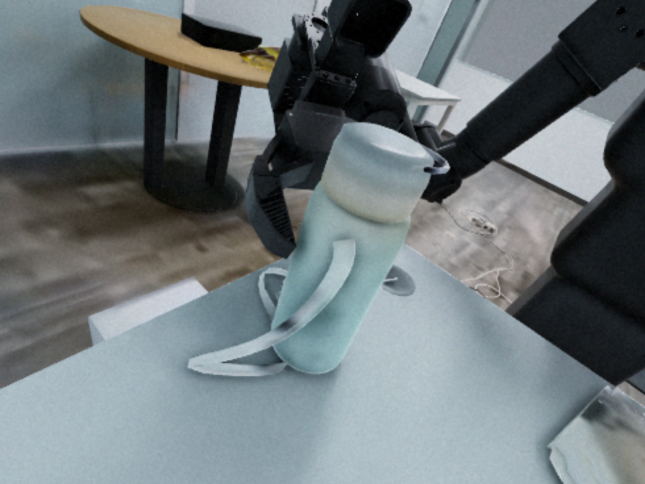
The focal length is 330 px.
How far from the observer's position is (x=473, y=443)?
1.004 ft

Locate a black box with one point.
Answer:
[200,26]

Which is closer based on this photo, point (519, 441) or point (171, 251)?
point (519, 441)

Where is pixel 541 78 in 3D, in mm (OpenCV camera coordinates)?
(298, -222, 486)

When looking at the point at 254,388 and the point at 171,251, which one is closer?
the point at 254,388

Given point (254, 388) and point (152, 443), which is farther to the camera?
point (254, 388)

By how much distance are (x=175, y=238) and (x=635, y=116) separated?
1.527m

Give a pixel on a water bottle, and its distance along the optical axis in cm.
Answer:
[312, 304], 23.3 cm

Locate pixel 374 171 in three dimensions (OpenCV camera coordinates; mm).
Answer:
(30, -41, 201)

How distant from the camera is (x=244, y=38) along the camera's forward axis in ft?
5.204

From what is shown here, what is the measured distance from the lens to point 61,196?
1483mm

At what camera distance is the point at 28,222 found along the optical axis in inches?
51.05

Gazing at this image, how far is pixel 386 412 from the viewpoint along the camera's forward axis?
0.302 m

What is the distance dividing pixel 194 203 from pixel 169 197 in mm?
127

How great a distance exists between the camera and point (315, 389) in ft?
0.970

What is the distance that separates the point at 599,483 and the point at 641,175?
350mm

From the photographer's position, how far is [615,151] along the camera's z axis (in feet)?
1.435

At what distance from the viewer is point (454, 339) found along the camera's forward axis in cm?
41.7

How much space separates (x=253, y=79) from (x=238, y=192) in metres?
0.834
